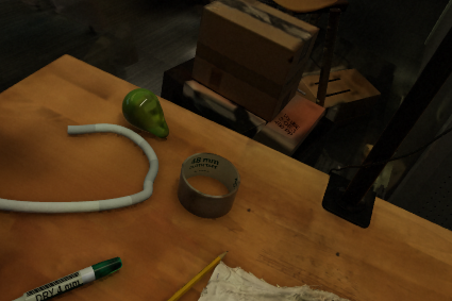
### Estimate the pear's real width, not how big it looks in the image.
61 millimetres.

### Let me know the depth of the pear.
653 millimetres.

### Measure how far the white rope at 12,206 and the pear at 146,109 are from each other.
239 millimetres.

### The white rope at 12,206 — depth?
521 millimetres.

